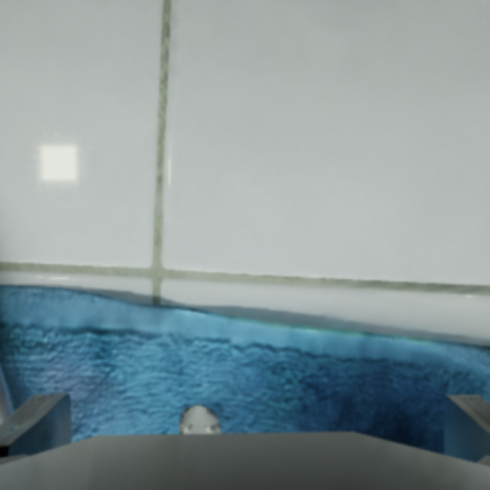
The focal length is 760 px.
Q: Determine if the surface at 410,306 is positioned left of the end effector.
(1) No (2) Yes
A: 1
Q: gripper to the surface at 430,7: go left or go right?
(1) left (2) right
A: 2
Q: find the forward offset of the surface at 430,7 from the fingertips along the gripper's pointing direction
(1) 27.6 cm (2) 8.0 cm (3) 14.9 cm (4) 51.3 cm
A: 2
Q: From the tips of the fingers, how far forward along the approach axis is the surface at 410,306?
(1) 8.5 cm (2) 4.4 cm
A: 1
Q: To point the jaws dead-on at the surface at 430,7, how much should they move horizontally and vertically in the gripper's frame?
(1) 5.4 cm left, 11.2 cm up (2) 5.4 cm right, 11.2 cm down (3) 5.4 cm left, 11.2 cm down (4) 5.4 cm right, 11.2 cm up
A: 4
